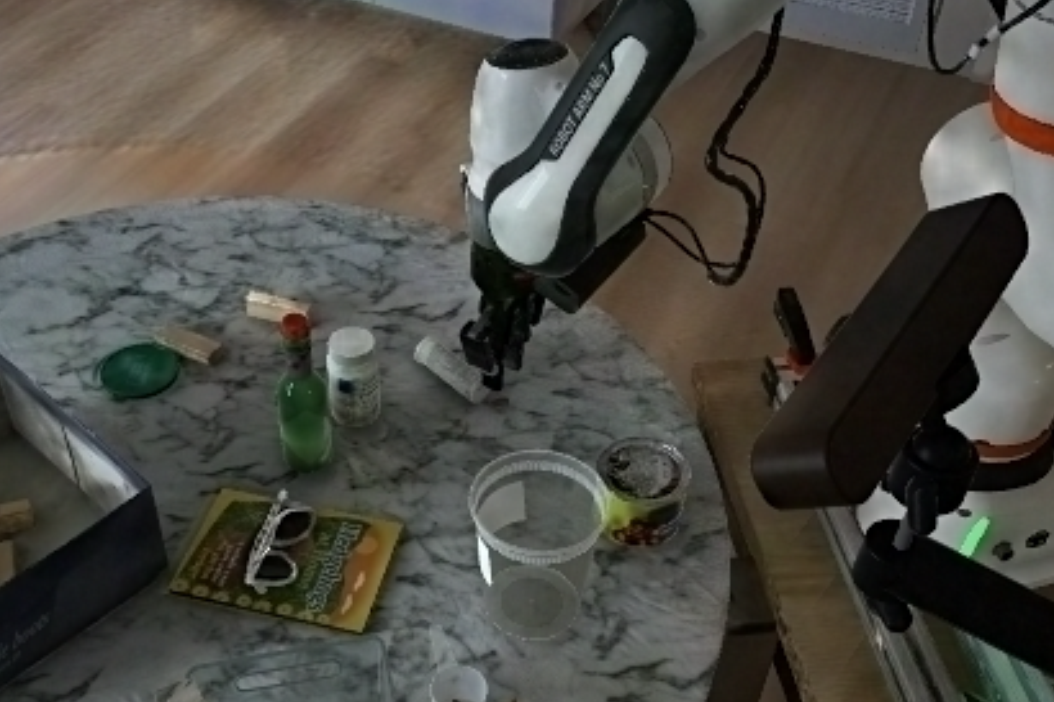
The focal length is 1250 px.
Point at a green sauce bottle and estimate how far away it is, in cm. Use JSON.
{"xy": [312, 399], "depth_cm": 118.0}
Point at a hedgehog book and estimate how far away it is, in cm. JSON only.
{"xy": [222, 549], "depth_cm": 116.6}
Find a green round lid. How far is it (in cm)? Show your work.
Pixel: (160, 363)
Edge pixels: (100, 371), (179, 371)
Size in the image = 179 - 100 = 79 px
Physical size ~ 8.5 cm
Distance = focal length * physical size / size in the image = 1250 * 8.5 / 79 = 134.5 cm
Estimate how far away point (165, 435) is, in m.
1.29
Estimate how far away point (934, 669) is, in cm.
105.9
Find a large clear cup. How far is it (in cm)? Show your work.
Pixel: (518, 525)
Edge pixels: (541, 450), (541, 640)
Size in the image = 640 - 450 = 190 px
Physical size ~ 16.6 cm
Distance = focal length * physical size / size in the image = 1250 * 16.6 / 190 = 109.2 cm
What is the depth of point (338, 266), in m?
1.49
